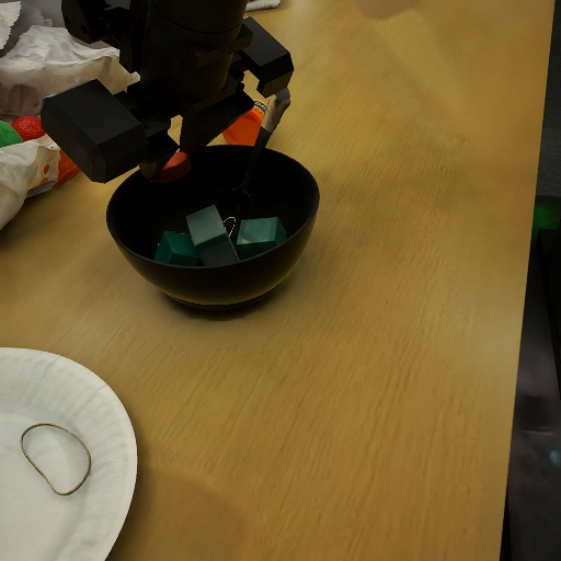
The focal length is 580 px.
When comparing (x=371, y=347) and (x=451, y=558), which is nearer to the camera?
(x=451, y=558)

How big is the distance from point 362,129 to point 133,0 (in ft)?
1.22

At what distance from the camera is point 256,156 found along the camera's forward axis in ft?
1.68

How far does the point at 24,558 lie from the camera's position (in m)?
0.32

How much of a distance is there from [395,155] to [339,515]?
41.0 centimetres

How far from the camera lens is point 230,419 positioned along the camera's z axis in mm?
387

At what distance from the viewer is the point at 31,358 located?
1.351ft

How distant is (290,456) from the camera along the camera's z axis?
36.5cm

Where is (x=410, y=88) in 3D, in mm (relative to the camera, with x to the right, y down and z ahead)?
(168, -249, 747)

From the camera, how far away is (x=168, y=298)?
47.6 centimetres

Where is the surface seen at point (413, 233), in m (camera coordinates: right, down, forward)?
(0.122, -0.043, 0.526)

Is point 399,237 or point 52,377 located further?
point 399,237

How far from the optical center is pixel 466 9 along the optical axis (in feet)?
3.14

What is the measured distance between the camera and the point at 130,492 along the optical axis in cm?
33.5

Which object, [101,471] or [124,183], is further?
[124,183]

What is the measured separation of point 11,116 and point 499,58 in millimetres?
651

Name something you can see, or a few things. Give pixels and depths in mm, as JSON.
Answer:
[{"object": "dark green block", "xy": [217, 237], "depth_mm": 451}]

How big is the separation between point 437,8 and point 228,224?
676 mm
